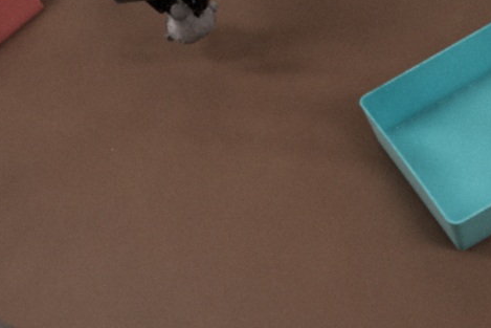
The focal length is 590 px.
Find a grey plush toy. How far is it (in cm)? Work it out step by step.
Pixel: (180, 17)
Edge pixels: (165, 20), (214, 23)
Size in the image = √((214 - 165)² + (23 - 20)²) = 49 px
True size ≈ 9.2 cm
Depth = focal length · true size / size in the image = 590 · 9.2 / 49 = 110.8 cm
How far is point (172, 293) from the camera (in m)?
0.897
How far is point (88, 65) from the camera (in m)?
1.288
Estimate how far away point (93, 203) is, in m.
1.054
